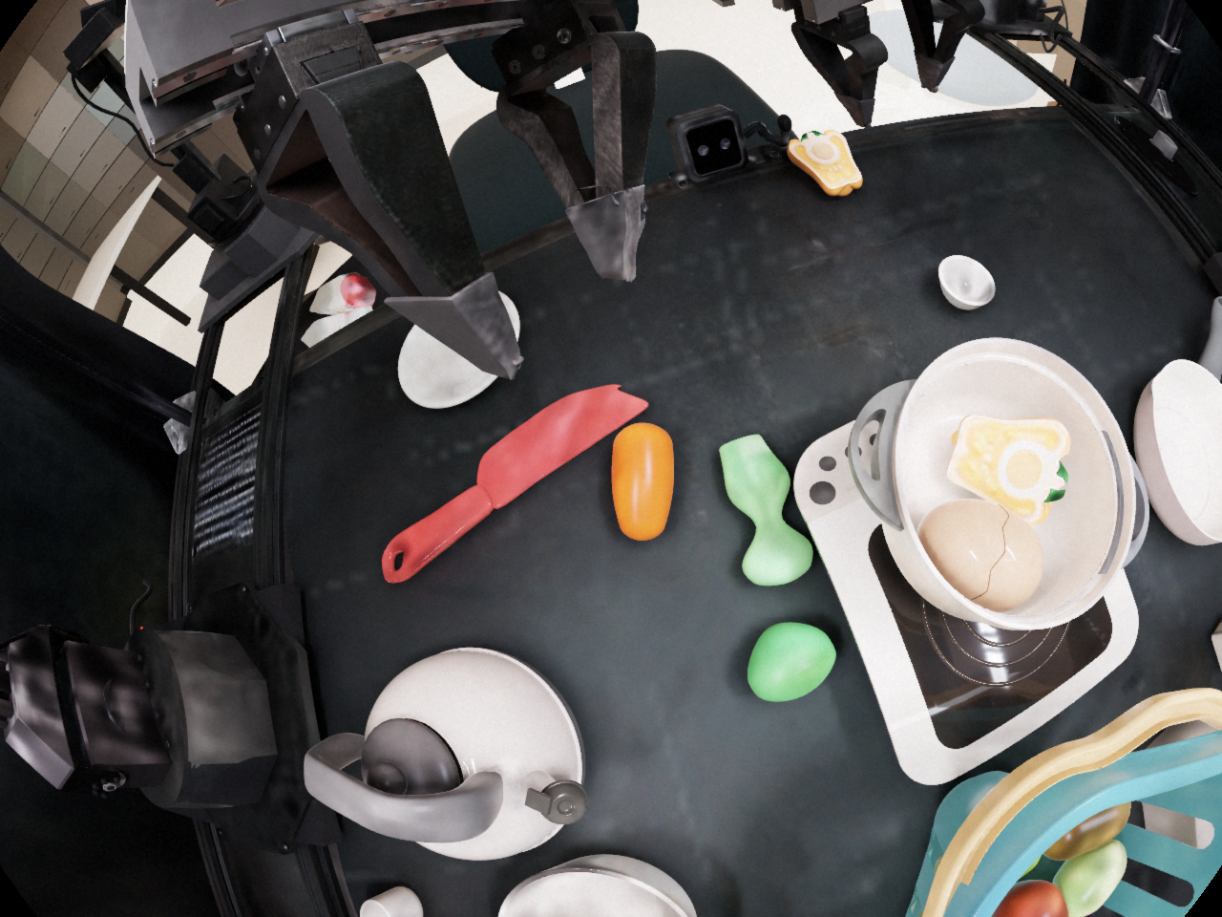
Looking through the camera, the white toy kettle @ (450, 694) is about 20.8 cm away.
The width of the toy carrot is 3.1 cm.
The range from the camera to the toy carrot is 24.6 cm.
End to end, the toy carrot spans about 5.9 cm.
